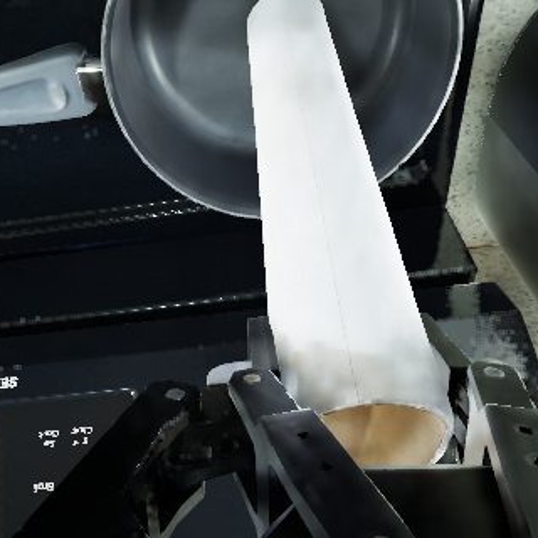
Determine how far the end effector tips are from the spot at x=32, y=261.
approx 0.384 m
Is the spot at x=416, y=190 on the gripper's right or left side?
Right.
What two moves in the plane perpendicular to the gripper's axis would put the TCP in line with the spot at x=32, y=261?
Shift 0.222 m left and 0.064 m down.
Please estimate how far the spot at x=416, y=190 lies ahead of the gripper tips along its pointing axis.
The spot at x=416, y=190 is 0.288 m ahead.
